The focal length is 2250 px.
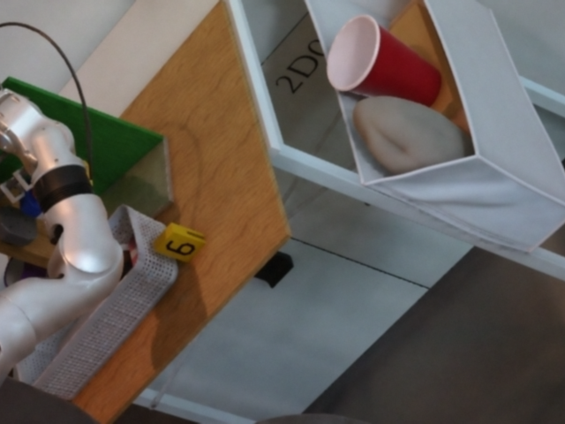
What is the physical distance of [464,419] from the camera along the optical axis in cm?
327.0

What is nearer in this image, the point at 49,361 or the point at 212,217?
the point at 212,217

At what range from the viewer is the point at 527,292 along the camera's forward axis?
3.244 metres

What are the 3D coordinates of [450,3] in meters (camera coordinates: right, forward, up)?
(0.211, 2.830, 0.262)

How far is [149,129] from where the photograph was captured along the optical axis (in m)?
2.692

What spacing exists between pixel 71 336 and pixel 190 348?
62.2 cm

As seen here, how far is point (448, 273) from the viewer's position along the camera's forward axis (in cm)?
339.9

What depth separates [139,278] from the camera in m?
2.527

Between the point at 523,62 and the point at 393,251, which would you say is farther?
the point at 393,251

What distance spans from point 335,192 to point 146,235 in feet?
2.216

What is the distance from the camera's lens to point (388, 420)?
340.6 centimetres

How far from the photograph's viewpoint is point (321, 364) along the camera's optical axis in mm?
3464

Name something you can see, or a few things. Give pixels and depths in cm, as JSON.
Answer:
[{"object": "red cup", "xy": [378, 65], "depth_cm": 264.0}, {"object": "grey octagonal block", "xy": [11, 228], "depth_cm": 260.6}, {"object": "yellow clip", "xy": [177, 238], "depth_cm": 250.4}]

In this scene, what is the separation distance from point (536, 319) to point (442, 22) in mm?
621

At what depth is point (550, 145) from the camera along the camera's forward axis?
276.0 cm

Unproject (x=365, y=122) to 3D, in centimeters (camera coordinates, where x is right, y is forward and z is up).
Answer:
(9.6, 259.0, 10.3)

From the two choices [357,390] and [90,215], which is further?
[357,390]

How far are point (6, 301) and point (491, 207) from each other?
662 mm
